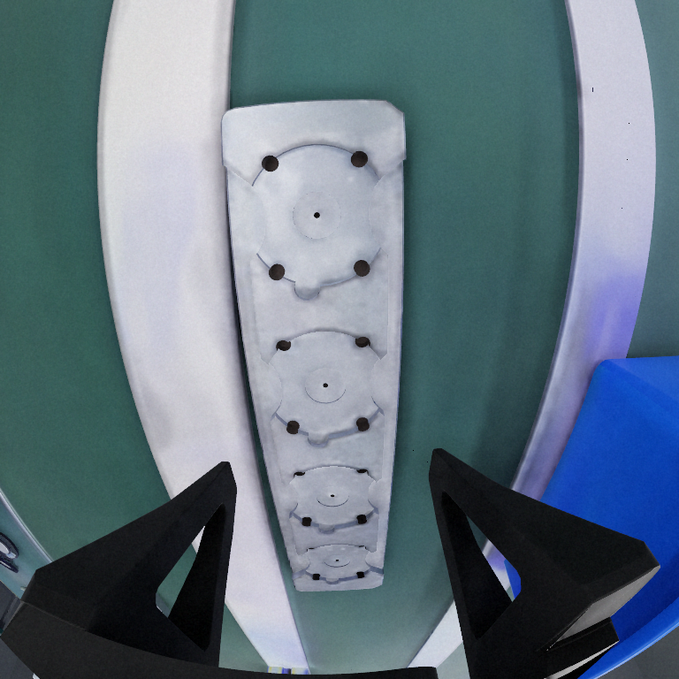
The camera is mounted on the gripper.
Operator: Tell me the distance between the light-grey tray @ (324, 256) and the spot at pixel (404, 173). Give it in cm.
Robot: approximately 3.5 centimetres
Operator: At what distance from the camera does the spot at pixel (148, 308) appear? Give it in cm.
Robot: approximately 10.0 centimetres
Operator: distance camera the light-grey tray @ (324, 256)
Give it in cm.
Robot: approximately 8.9 centimetres
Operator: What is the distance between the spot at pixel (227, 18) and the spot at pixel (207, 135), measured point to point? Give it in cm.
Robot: approximately 4.1 centimetres
